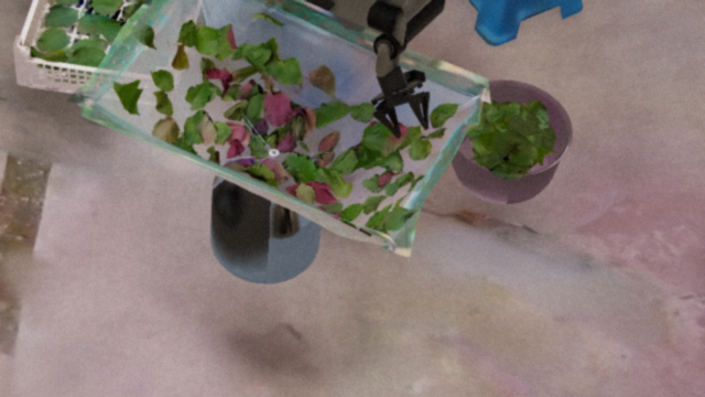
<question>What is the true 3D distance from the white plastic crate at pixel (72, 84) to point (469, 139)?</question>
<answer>0.95 m.</answer>
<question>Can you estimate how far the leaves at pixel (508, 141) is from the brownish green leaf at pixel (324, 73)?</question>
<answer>0.52 m.</answer>
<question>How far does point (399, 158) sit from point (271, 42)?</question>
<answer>0.41 m.</answer>
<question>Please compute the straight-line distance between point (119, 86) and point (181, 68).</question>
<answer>0.22 m.</answer>
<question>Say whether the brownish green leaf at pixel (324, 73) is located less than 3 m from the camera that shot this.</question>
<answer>Nope.</answer>
